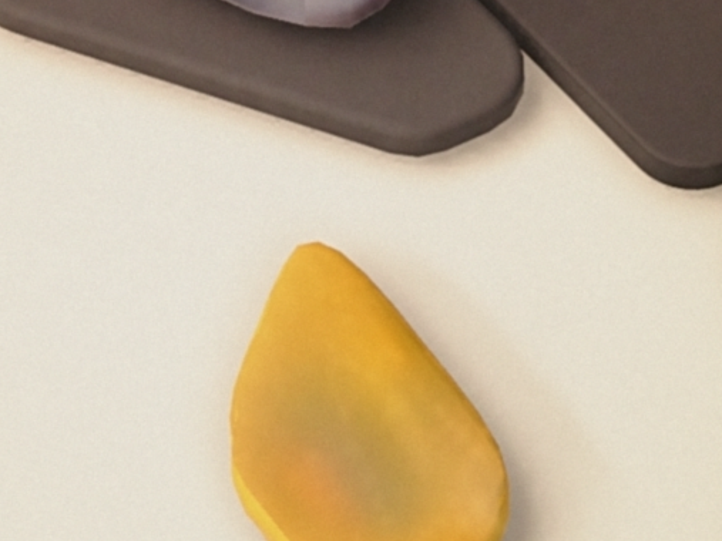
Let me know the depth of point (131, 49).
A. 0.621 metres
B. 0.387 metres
A.
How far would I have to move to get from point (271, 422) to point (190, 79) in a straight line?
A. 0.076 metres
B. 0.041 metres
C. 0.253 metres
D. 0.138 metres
A.
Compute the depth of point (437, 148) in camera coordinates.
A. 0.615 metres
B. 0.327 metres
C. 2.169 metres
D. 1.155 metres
A.
